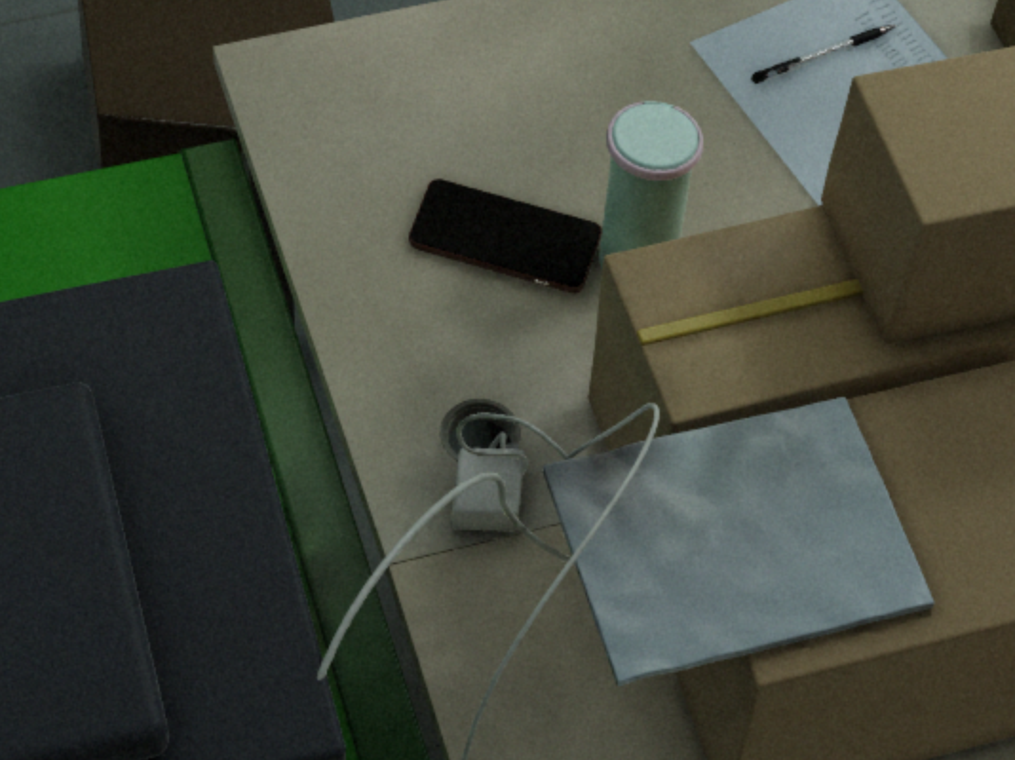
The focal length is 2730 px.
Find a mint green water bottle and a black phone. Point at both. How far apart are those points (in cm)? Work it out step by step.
Mint green water bottle: at (673, 141), depth ≈ 233.6 cm
Black phone: at (457, 232), depth ≈ 249.9 cm
Offset across the image ≈ 20.5 cm
Depth offset = 249.9 - 233.6 = 16.3 cm
Straight-line distance = sqrt(offset across the image^2 + depth offset^2) = sqrt(20.5^2 + 16.3^2) = 26.2 cm
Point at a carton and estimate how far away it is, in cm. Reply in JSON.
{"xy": [919, 519], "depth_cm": 209.4}
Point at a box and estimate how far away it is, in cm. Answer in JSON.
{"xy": [949, 190], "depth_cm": 206.7}
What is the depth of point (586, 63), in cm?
264.0
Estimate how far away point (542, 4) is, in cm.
268.3
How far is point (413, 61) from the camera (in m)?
2.632
